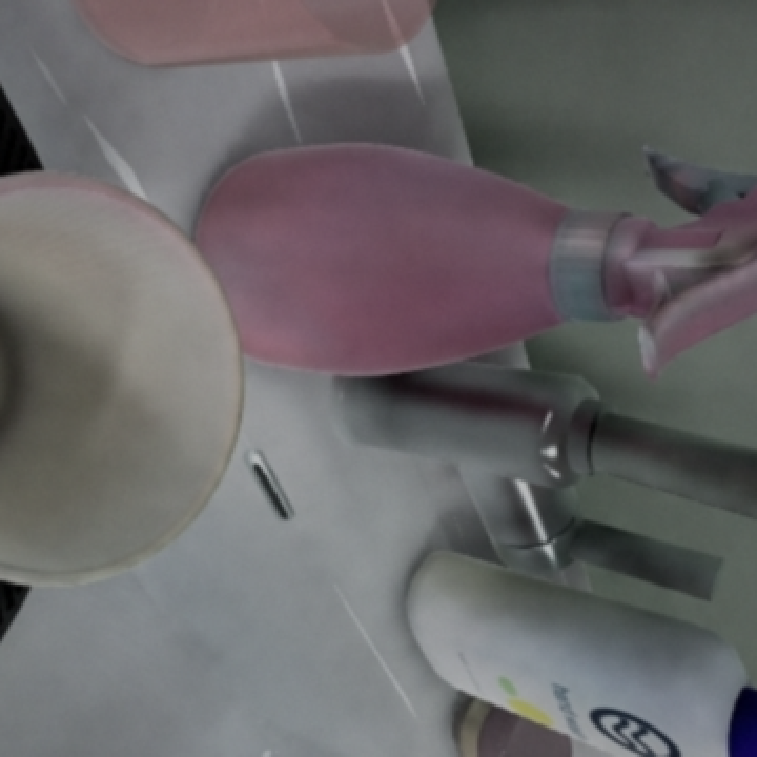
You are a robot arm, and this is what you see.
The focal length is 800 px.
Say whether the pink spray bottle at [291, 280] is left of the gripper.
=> no
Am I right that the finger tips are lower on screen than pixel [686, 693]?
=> No.
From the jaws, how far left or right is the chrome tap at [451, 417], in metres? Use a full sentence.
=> The lateral move that lines the hand up with the chrome tap at [451, 417] is 0.116 metres to the right.
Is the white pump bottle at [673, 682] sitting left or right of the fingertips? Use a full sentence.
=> With the gripper as reference, the white pump bottle at [673, 682] sits to the right.
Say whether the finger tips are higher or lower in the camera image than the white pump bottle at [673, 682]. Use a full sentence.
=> The finger tips are higher in the camera image.
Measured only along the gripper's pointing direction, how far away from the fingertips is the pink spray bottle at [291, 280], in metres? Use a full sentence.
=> The along-axis distance from the fingertips to the pink spray bottle at [291, 280] works out to 0.056 metres.
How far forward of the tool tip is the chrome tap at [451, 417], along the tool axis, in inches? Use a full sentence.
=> The gripper's remaining advance to be level with the chrome tap at [451, 417] is 4.7 inches.
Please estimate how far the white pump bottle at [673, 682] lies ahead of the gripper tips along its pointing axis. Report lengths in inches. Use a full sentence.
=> The forward distance from the fingertips along the tool axis to the white pump bottle at [673, 682] is 5.1 inches.
